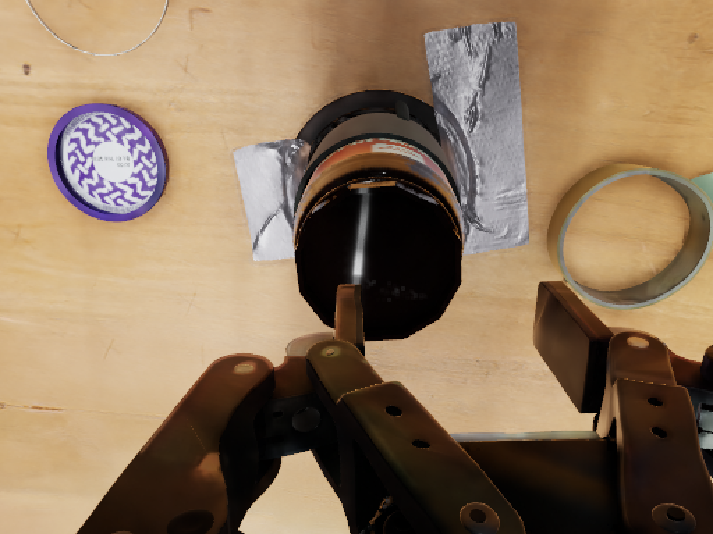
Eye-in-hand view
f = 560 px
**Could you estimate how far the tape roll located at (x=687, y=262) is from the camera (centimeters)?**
31.9 cm

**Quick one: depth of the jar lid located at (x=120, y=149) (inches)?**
12.6 in

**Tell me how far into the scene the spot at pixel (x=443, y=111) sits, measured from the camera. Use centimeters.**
30.6 cm

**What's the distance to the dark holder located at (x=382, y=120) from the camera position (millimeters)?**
277 mm

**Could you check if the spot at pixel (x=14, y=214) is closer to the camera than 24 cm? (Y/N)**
N

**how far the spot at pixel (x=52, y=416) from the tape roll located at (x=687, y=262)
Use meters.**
0.424 m

